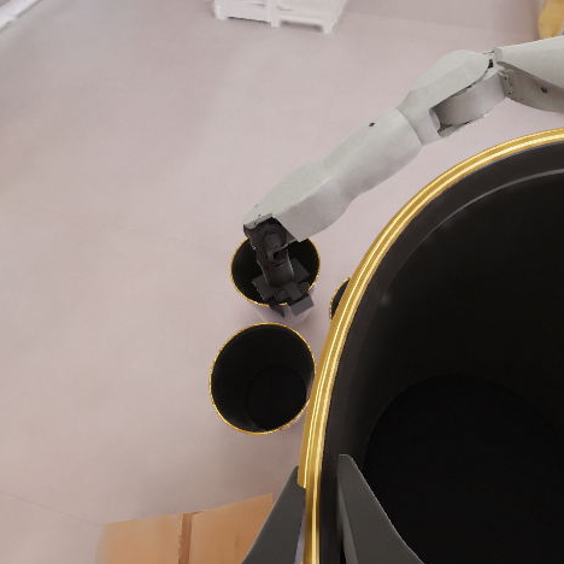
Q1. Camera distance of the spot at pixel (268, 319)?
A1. Somewhere near 1184 mm.

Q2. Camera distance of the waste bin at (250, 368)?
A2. Somewhere near 1152 mm.

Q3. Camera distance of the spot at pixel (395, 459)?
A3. Somewhere near 329 mm.

